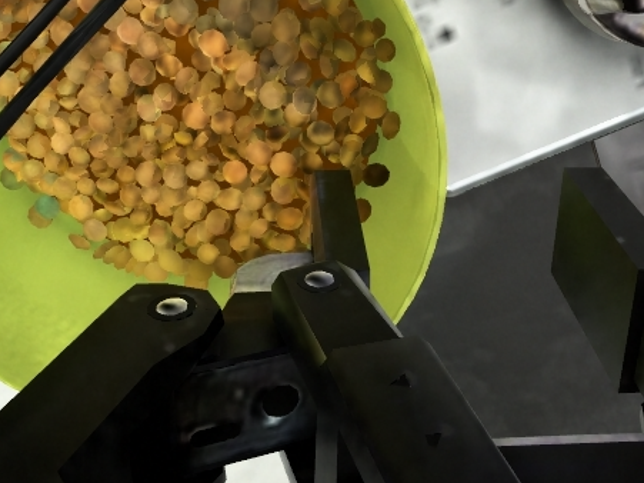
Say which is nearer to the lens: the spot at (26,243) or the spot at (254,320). The spot at (254,320).
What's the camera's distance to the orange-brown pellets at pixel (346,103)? 21.5 cm.
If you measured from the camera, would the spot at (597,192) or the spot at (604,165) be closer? The spot at (597,192).
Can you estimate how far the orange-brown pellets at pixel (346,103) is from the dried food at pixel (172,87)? 3.8 cm.
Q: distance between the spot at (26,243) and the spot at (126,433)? 13.6 cm.
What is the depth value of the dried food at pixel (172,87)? 21.3 cm.
